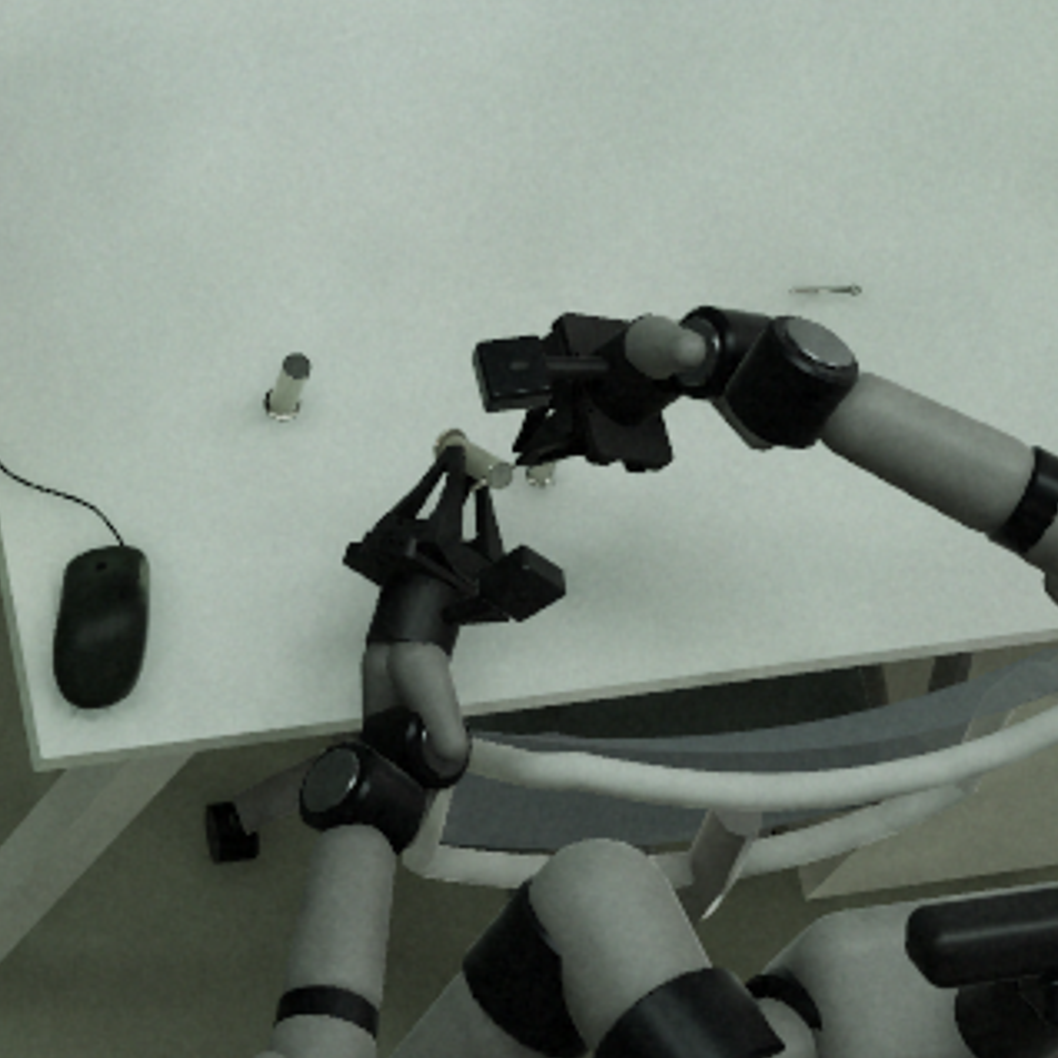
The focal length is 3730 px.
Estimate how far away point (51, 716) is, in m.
2.481
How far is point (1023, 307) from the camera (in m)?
2.700
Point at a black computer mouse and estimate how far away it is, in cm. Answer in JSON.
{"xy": [94, 643], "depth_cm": 246.5}
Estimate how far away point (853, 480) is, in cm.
262.9
